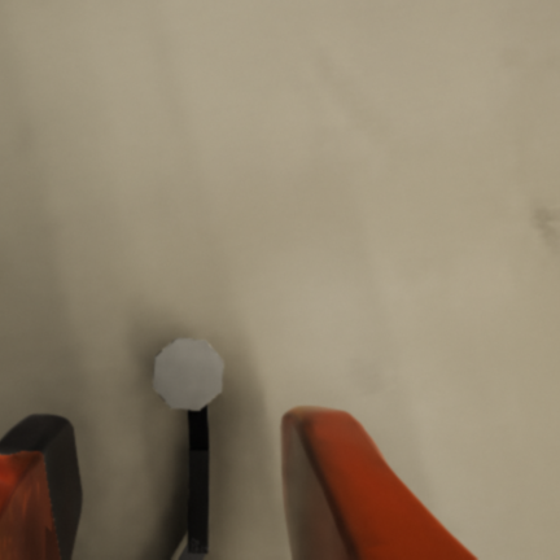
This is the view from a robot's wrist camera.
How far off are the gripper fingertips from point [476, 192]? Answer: The fingertips are 102 millimeters from point [476, 192].
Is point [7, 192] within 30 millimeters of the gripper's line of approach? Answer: No.
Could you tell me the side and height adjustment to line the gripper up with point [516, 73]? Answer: About 82 millimeters to the right and 54 millimeters up.
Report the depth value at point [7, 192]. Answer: I'd say 144 millimeters.
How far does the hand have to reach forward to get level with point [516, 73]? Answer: Roughly 84 millimeters ahead of the tips.
